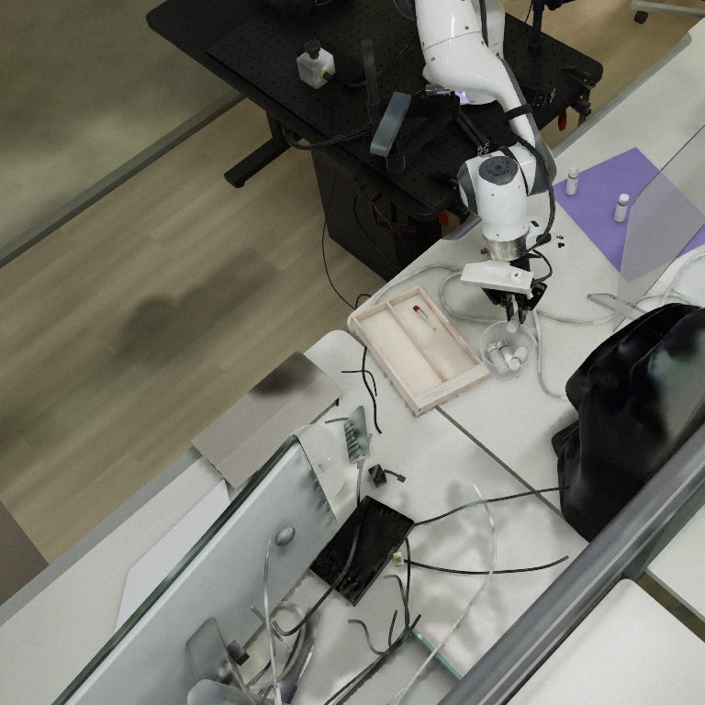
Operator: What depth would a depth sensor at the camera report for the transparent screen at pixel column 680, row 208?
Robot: Estimated at 1.74 m.
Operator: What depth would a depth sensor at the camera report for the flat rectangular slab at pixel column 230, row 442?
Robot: Estimated at 1.74 m.
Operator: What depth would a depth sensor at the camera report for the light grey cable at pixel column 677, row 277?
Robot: Estimated at 1.87 m.
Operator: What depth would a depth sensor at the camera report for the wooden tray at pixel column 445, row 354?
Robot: Estimated at 1.84 m.
